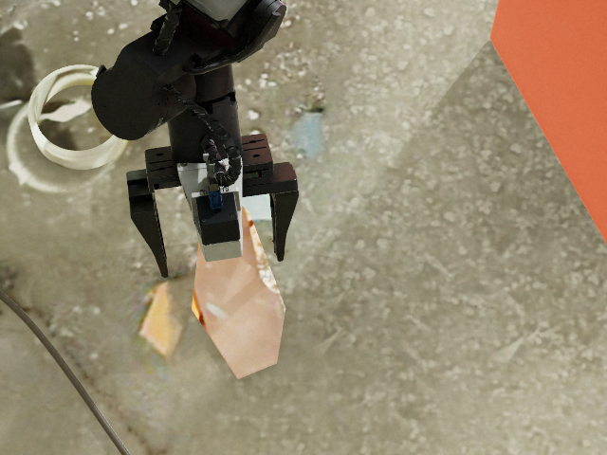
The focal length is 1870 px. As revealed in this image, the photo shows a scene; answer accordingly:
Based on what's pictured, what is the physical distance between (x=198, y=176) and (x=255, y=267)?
0.123 m

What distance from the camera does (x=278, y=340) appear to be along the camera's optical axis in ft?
5.029

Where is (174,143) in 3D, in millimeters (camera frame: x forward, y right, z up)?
(1484, -102, 67)

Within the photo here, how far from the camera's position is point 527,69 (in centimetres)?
157.2

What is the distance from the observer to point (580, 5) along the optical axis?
1.396 metres

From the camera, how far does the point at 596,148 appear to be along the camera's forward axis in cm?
149.4

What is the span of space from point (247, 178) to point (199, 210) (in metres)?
0.081

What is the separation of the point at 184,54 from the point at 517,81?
13.56 inches

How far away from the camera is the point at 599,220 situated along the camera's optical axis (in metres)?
1.558

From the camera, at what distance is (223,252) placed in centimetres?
143.3

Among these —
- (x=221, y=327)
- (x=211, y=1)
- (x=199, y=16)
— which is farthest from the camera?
(x=221, y=327)

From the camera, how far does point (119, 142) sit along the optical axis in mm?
1581

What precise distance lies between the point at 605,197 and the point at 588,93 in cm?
10.4

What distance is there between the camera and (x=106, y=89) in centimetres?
140.1

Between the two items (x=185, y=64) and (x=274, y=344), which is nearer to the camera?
(x=185, y=64)

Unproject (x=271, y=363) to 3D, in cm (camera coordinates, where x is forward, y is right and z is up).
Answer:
(152.6, -2.6, -11.1)

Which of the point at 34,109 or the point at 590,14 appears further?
the point at 34,109
